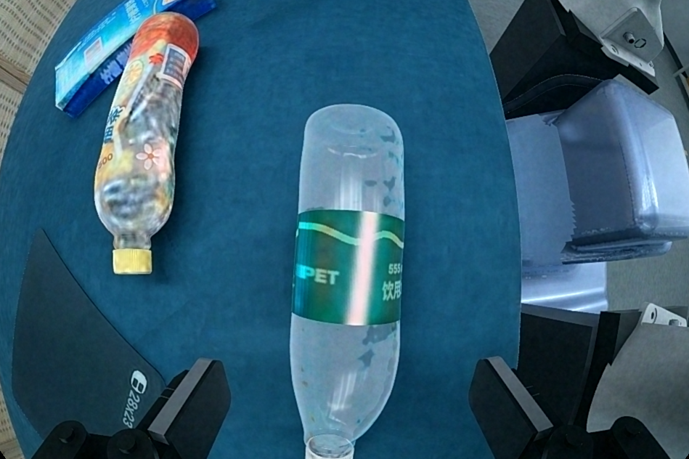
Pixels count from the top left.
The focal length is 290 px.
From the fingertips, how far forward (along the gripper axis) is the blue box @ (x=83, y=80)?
13.3 cm

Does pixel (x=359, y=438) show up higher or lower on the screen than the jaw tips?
lower

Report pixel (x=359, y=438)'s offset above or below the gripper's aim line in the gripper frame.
12.4 cm down

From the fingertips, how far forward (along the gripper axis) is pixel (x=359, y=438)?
6.6 cm

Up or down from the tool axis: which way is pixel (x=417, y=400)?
down

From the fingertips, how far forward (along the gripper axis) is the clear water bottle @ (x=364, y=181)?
6.4 cm

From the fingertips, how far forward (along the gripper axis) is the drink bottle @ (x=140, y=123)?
8.3 cm

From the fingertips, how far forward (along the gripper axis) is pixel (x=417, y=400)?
7.7 cm

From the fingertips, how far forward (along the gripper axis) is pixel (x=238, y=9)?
19.2 cm

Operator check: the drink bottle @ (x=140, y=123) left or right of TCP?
left

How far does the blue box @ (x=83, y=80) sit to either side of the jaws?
28.4 cm left

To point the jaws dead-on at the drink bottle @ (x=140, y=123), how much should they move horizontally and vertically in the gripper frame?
14.1 cm left, then 10.8 cm up

